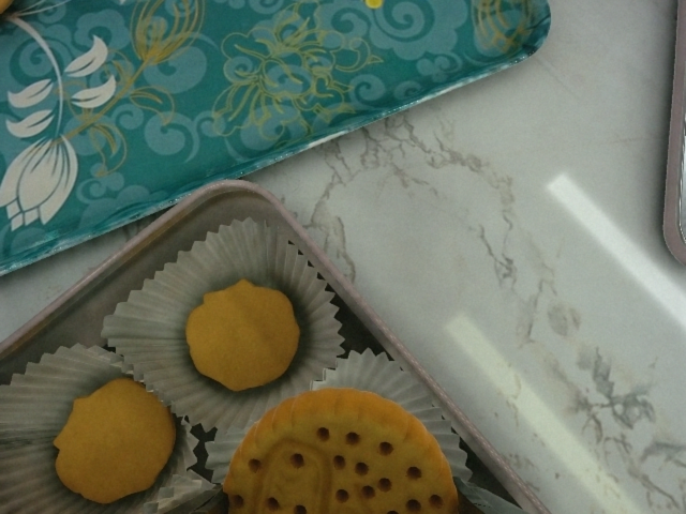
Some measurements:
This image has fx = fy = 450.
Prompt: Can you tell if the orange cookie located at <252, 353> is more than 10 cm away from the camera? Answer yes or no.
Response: yes

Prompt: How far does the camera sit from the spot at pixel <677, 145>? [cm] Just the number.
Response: 19.4

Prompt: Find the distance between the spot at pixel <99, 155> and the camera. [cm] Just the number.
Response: 19.9

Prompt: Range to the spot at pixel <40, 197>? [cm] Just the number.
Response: 19.4

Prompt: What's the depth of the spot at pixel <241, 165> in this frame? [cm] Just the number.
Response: 19.1

